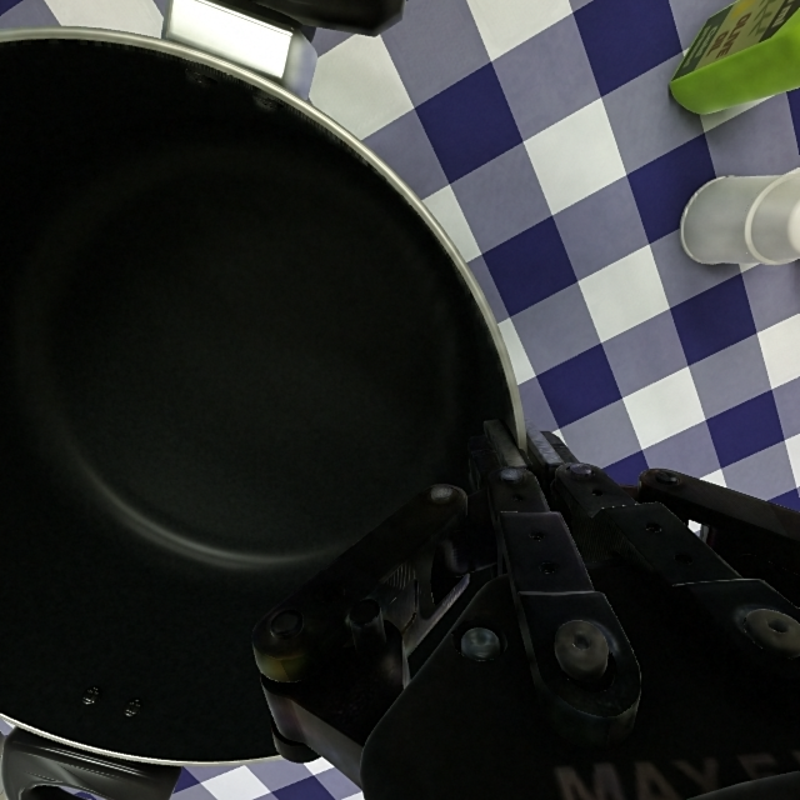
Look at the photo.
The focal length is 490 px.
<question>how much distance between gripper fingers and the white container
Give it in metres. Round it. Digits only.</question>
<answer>0.18</answer>
